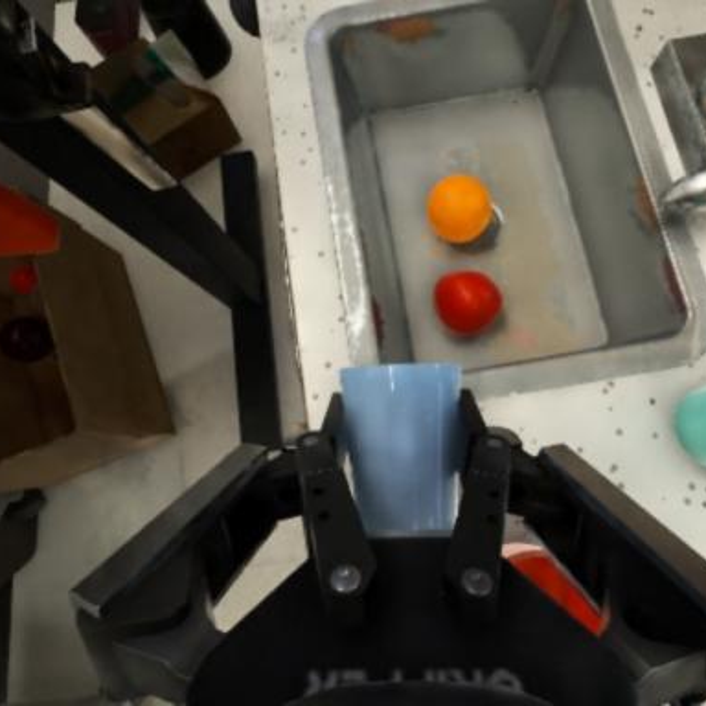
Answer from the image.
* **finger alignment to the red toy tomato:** 0.041 metres right, 0.026 metres up
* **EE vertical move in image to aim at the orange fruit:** Up
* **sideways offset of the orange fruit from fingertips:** 0.044 metres right
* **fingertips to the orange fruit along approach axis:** 0.119 metres
